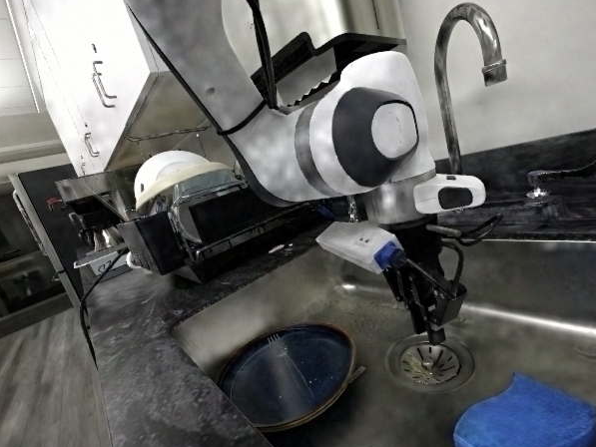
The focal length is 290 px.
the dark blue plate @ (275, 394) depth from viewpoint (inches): 15.9
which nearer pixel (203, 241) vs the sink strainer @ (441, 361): sink strainer @ (441, 361)
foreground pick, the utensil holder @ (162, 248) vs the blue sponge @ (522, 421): blue sponge
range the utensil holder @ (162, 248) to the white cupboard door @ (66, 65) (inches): 54.7
